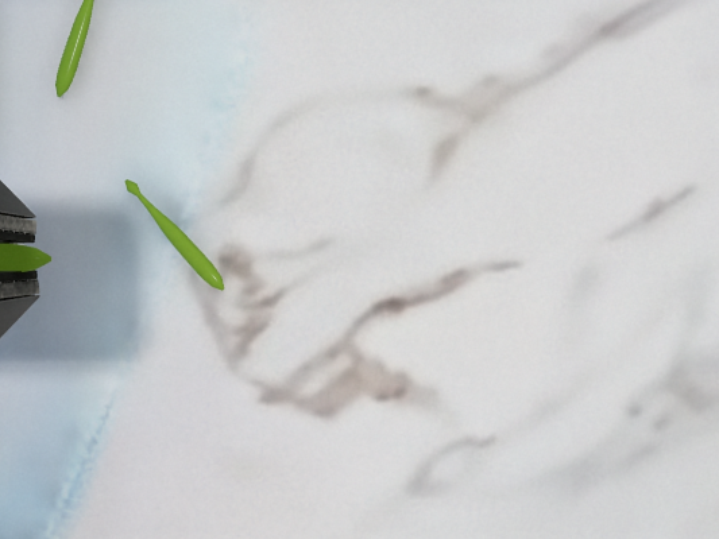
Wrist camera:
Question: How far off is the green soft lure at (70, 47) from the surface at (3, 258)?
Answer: around 11.8 cm

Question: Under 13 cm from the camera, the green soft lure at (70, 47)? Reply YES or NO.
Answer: NO

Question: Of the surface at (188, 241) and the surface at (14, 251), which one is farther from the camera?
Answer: the surface at (188, 241)

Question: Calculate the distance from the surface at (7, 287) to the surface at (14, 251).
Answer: around 0.8 cm

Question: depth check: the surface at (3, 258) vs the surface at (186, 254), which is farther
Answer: the surface at (186, 254)

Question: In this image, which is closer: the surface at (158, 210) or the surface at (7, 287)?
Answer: the surface at (7, 287)

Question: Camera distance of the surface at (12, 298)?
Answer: around 15.4 cm

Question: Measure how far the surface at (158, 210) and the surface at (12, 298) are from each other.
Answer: around 10.2 cm

